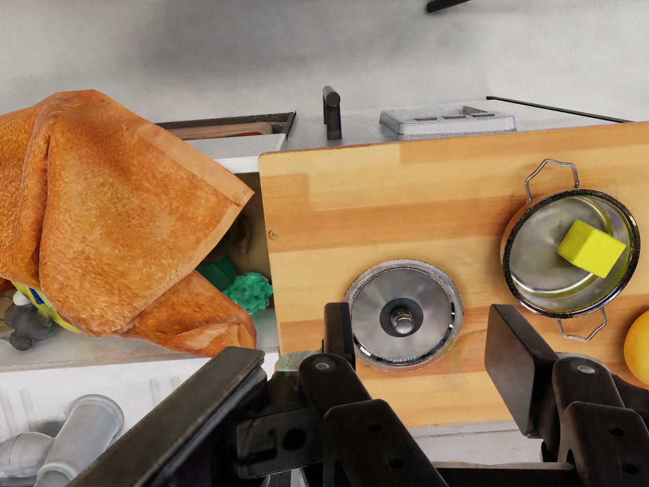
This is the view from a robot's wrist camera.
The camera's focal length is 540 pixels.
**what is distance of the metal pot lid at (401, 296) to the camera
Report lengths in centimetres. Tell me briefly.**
About 43.0 centimeters from the camera.

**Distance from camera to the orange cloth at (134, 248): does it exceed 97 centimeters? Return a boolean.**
false

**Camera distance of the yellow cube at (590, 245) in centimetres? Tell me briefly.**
Maybe 39.1 centimeters.

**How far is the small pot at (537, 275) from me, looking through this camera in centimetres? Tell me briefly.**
43.1 centimeters from the camera.

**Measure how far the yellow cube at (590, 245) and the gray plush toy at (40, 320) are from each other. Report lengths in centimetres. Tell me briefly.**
roughly 45.6 centimeters

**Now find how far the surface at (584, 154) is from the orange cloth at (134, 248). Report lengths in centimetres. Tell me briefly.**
roughly 33.9 centimeters

